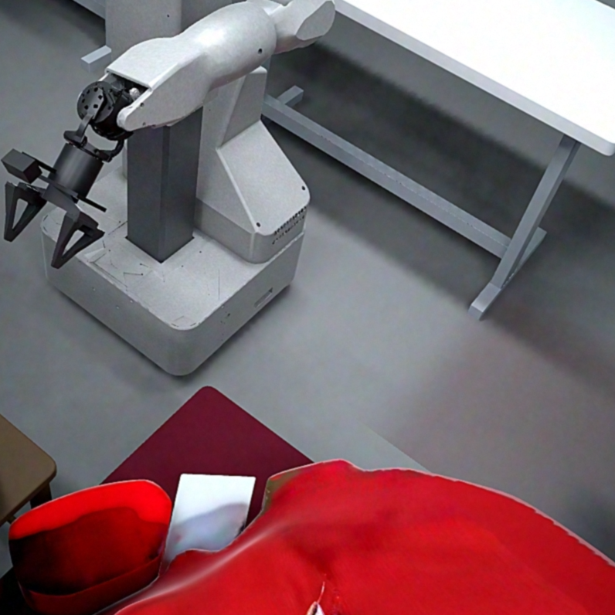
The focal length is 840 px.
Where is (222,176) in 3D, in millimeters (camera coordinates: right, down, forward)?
(-201, -312, 1975)

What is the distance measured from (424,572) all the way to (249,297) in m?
1.09

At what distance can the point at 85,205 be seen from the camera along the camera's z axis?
82.41 inches

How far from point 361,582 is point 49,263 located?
132.0 cm

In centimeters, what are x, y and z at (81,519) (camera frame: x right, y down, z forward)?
(-34.8, 32.6, 130.0)

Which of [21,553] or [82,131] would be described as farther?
[21,553]

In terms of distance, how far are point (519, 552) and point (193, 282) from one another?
3.498ft

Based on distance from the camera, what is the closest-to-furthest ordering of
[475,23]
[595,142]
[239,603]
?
[239,603]
[595,142]
[475,23]

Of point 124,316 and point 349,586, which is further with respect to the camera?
point 124,316

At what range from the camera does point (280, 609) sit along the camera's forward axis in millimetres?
1061

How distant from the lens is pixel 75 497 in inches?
52.76

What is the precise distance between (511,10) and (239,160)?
775 millimetres

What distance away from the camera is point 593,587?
114.2 centimetres

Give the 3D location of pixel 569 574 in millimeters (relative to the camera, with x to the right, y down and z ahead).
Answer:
(356, 363, 1159)

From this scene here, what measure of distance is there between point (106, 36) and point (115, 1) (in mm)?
1390

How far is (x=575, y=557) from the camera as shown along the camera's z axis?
3.909 ft

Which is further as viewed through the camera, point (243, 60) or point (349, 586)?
point (243, 60)

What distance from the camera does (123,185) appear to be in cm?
215.9

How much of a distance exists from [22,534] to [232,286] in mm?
853

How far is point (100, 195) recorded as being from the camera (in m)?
2.13

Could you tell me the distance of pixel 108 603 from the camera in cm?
134.6

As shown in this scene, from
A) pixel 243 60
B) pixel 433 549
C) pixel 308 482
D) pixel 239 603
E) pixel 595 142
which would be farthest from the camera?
pixel 595 142

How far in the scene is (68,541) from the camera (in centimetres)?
128.5
